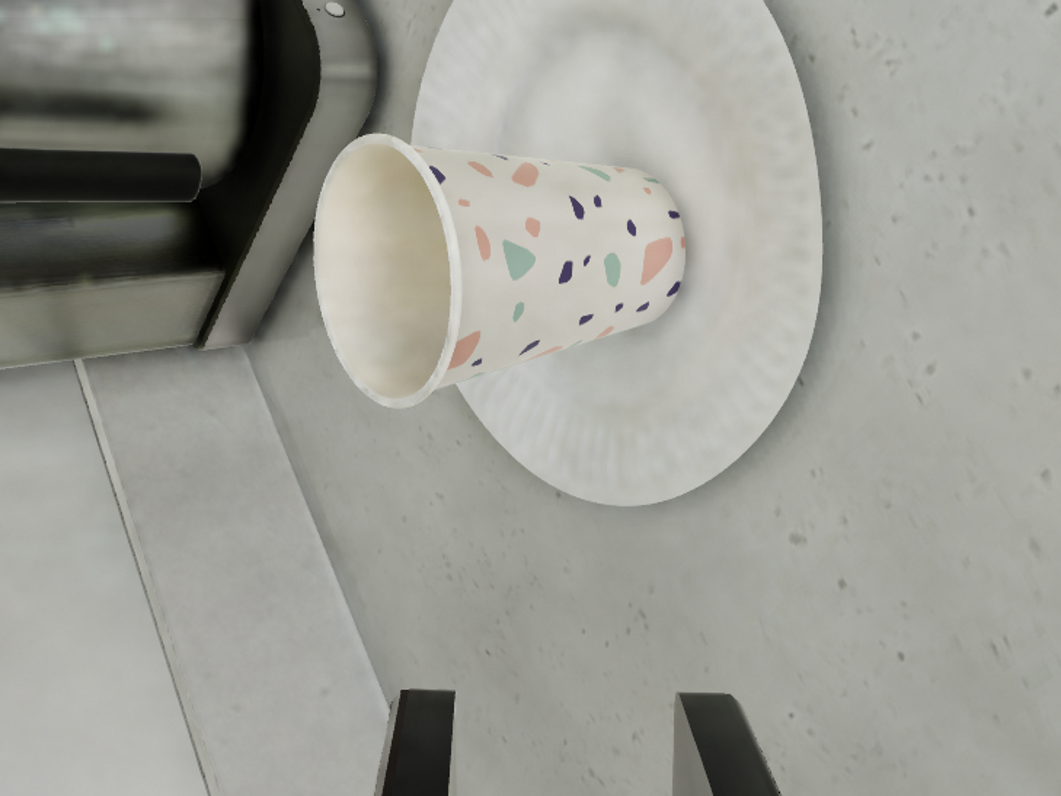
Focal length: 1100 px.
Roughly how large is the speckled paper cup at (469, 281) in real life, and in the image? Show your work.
Actual span ≈ 12.7 cm
Edges: (314, 260), (666, 309)
Span in pixels = √((666 - 314)² + (309 - 260)²) = 355 px
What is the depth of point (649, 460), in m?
0.41
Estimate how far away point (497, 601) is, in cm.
51.9
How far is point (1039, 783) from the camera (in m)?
0.31
